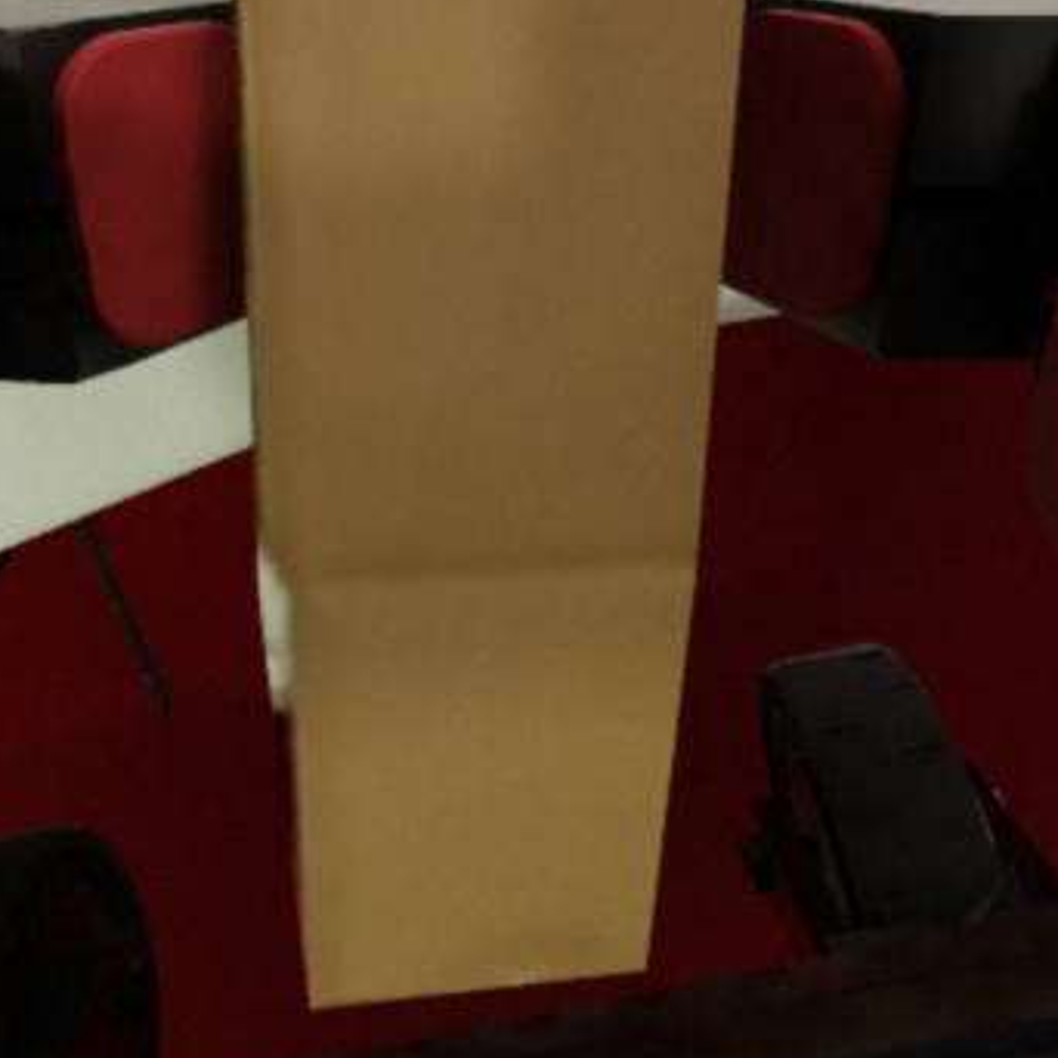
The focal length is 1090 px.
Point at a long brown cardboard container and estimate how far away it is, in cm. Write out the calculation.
Position in the image: (508, 508)
Endpoints: (245, 281), (720, 281)
Size in the image = 720 - 245 = 475 px
Actual size ≈ 5.7 cm
Distance from the camera = focal length * actual size / size in the image = 1090 * 5.7 / 475 = 13.1 cm
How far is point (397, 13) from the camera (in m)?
0.119
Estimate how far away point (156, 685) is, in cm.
46.2
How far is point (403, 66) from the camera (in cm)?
12.1
